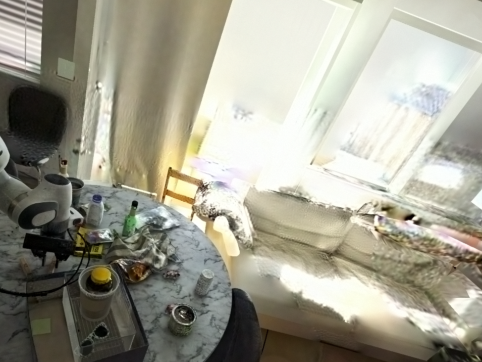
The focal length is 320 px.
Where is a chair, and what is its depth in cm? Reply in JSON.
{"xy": [38, 106], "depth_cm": 229.7}
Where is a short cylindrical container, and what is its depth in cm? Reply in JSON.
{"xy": [179, 317], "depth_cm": 109.2}
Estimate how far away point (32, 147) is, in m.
2.287
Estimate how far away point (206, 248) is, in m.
1.477
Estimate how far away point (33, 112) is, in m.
2.318
